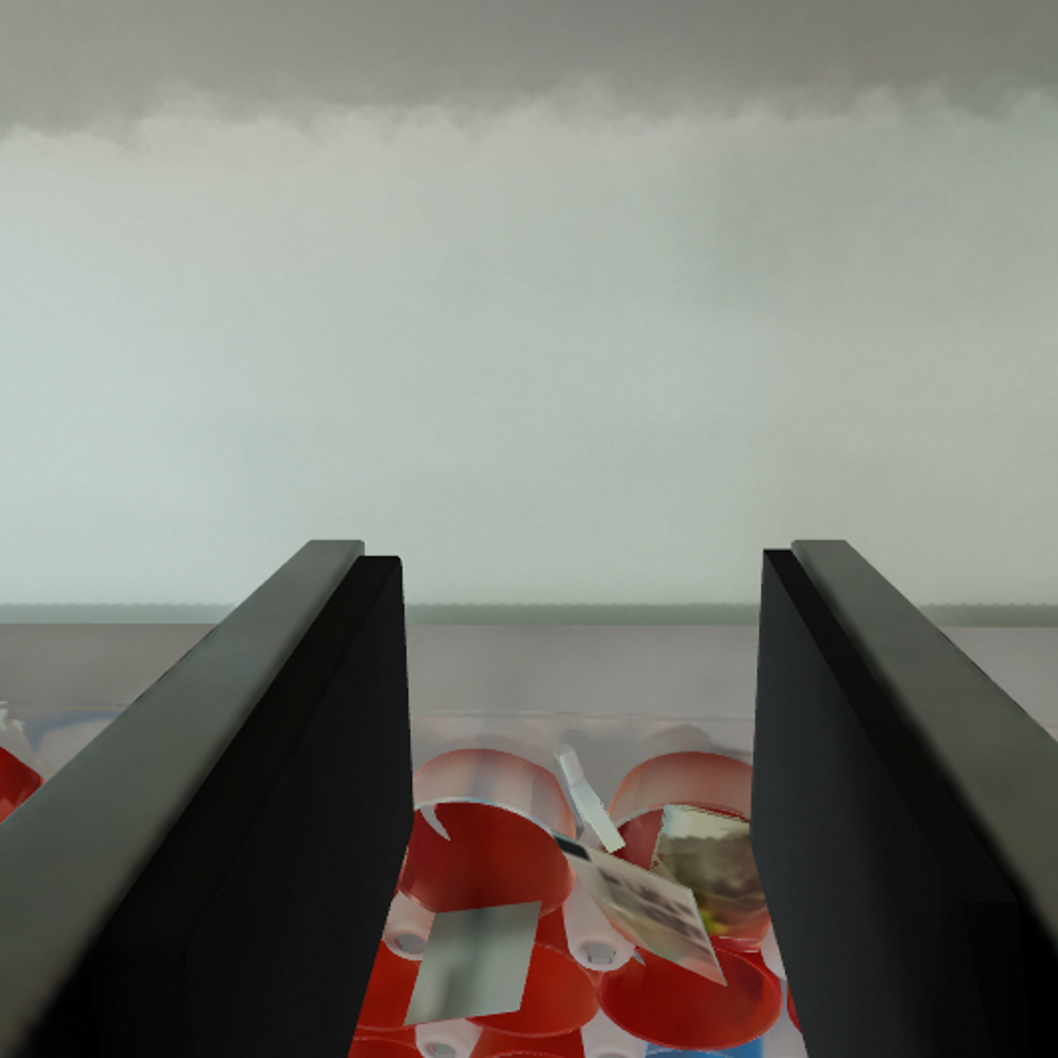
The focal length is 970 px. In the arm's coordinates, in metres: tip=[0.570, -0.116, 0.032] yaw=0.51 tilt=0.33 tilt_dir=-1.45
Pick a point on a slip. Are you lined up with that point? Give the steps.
Slip: pixel (481, 955)
Spot straight below the gripper: (645, 323)
Gap right in the image: about -0.020 m
Gap up in the image: about -0.087 m
Image right, in the arm's axes = (cos(yaw), sin(yaw)) = (cos(0.51), sin(0.51)) = (0.873, 0.488)
Image up, in the arm's axes = (-sin(yaw), cos(yaw)) = (-0.488, 0.873)
Move = gap right * image right + gap up * image up = -0.020 * (0.873, 0.488) + (-0.087) * (-0.488, 0.873) = (0.025, -0.086) m
Goal = tip + move = (0.570, -0.116) + (0.025, -0.086) = (0.595, -0.202) m
Length of the move = sqrt(0.025^2 + (-0.086)^2) = 0.090 m
Lined up (within 0.02 m)? 0.090 >= 0.02, so no
